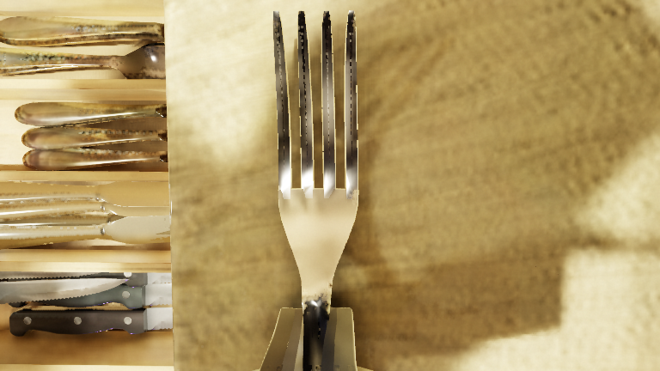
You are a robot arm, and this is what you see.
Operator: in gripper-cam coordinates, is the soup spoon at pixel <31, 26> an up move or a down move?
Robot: up
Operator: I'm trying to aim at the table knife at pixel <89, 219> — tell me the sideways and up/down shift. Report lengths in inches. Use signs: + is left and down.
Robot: [6.9, -0.6]
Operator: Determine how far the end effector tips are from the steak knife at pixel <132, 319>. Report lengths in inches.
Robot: 8.4
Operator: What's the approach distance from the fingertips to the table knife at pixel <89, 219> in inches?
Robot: 5.4
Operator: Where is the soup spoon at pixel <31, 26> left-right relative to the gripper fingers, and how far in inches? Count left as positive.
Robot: 8.1
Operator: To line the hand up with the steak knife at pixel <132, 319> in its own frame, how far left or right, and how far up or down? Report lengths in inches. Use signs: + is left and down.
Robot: [5.8, 2.5]
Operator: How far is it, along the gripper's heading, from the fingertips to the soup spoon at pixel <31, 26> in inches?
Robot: 5.1
